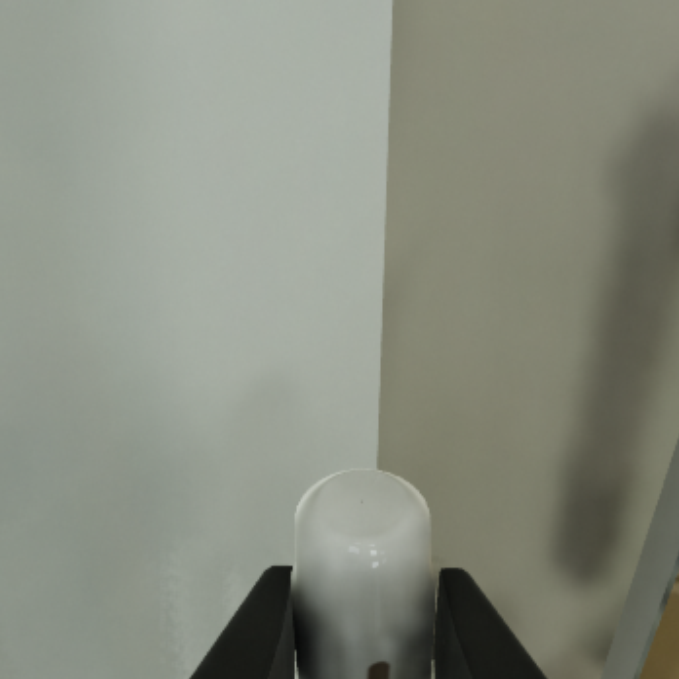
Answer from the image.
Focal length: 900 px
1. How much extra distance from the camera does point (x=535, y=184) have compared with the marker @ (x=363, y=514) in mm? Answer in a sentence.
I'd say 41 millimetres.
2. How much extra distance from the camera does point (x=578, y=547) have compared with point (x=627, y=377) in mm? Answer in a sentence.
I'd say 27 millimetres.
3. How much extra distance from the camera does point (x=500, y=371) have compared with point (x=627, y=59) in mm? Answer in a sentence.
I'd say 40 millimetres.
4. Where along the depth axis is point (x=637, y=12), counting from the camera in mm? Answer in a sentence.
The depth is 113 millimetres.
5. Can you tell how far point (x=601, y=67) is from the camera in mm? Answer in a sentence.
It's about 119 millimetres away.
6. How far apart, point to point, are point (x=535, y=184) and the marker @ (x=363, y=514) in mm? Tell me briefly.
Approximately 64 millimetres.
